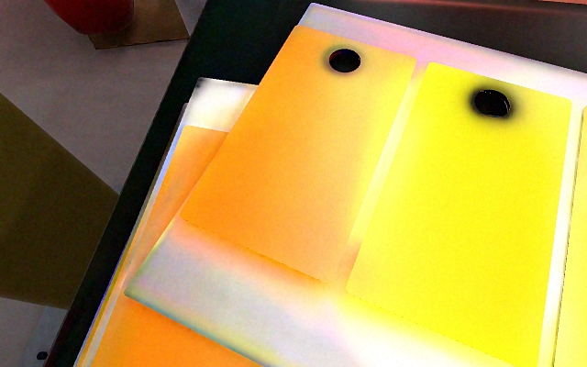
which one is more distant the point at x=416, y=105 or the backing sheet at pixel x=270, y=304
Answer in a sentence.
Between the backing sheet at pixel x=270, y=304 and the point at x=416, y=105, the one that lies farther from the camera is the point at x=416, y=105.
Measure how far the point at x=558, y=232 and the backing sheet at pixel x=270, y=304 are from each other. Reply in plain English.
Straight-line distance, the point at x=558, y=232 to the backing sheet at pixel x=270, y=304: 0.076 metres.
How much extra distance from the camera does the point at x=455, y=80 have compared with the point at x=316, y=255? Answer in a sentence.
Along the viewing axis, the point at x=455, y=80 lies beyond the point at x=316, y=255 by 0.024 metres.
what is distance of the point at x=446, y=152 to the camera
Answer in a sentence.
From the viewpoint of this photo, the point at x=446, y=152 is 0.101 metres away.
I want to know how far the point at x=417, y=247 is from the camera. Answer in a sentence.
The camera sees the point at x=417, y=247 at a depth of 0.089 metres.
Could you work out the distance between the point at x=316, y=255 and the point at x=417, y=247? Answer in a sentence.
A straight line from the point at x=316, y=255 to the point at x=417, y=247 would be 0.026 metres long.
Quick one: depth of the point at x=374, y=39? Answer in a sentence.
From where the picture was taken, the point at x=374, y=39 is about 0.123 metres away.
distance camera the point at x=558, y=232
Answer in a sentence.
The distance between the lens and the point at x=558, y=232 is 0.090 metres.
